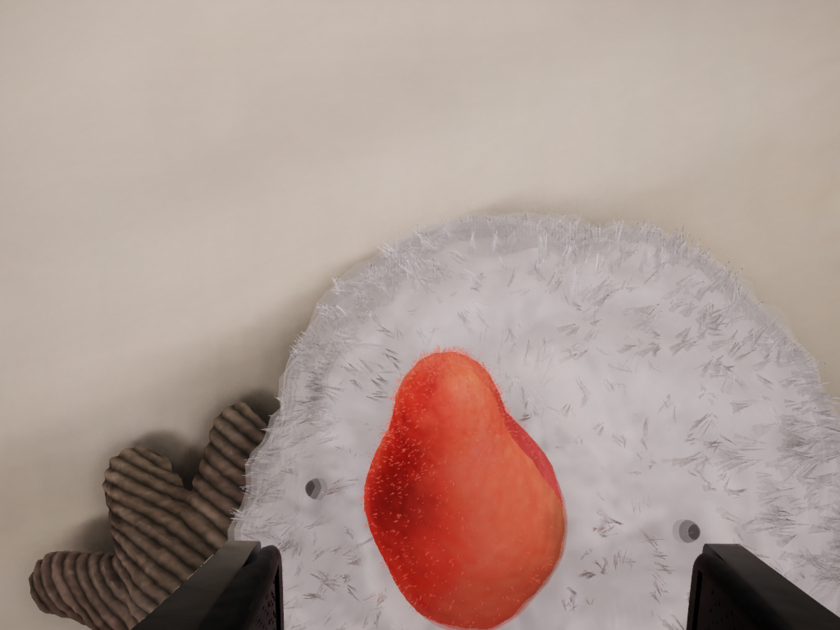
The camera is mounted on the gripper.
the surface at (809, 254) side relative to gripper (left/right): right
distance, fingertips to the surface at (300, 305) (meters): 0.10
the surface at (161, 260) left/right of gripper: left
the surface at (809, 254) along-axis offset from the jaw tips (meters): 0.09
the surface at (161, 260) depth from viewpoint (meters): 0.20
